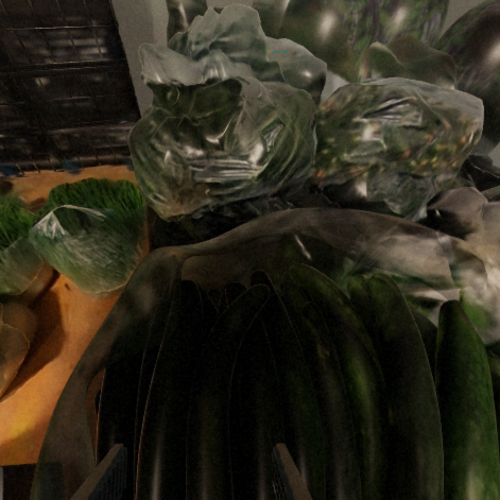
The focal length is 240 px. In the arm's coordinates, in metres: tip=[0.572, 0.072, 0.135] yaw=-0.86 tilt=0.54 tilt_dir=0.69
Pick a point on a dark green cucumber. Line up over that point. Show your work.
Dark green cucumber: at (203, 476)
Spot straight below the gripper: (206, 449)
Offset right in the image ≈ -0.002 m
Offset up in the image ≈ -0.015 m
Image right, in the arm's axes = (cos(yaw), sin(yaw)) = (cos(-0.86), sin(-0.86)) = (0.652, -0.758)
Image up, in the arm's axes = (-sin(yaw), cos(yaw)) = (0.758, 0.652)
Move = offset right × image right + offset up × image up = -0.002 × (0.652, -0.758) + (-0.015) × (0.758, 0.652) = (-0.013, -0.008) m
New position = tip + move = (0.572, 0.072) + (-0.013, -0.008) = (0.559, 0.064) m
Length of the move = √((-0.013)² + (-0.008)²) = 0.015 m
Already lined up (within 0.02 m)? 0.015 < 0.02, so yes
